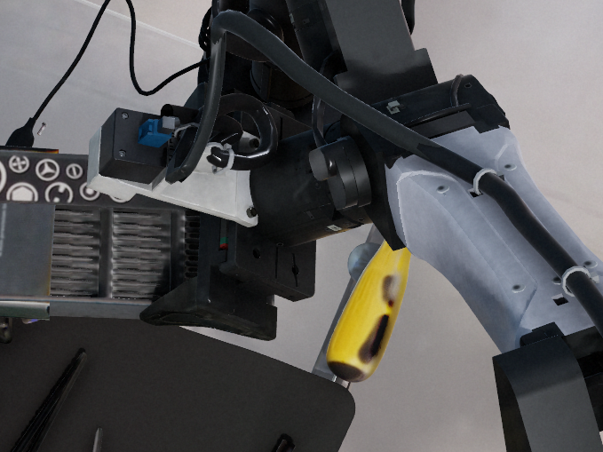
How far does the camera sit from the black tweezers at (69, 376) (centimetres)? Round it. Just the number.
138
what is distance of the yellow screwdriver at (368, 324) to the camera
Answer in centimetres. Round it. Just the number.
138
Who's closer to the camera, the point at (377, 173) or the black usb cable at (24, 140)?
point at (377, 173)
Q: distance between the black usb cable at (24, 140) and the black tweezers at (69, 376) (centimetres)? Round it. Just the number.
16
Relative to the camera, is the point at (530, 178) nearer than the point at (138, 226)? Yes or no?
yes
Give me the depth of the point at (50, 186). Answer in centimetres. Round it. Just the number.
132
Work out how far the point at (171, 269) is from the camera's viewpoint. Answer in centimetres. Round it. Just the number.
131
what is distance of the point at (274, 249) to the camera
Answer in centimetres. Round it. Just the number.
125
